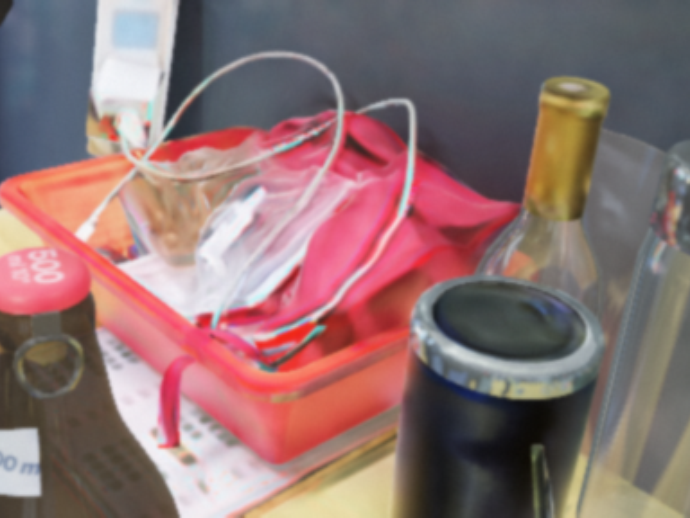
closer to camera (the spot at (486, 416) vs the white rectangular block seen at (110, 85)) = The spot at (486, 416).
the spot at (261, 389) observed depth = 45.4 centimeters.
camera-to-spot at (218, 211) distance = 58.9 centimeters.
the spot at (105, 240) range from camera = 68.6 centimeters.
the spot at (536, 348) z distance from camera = 36.0 centimeters.
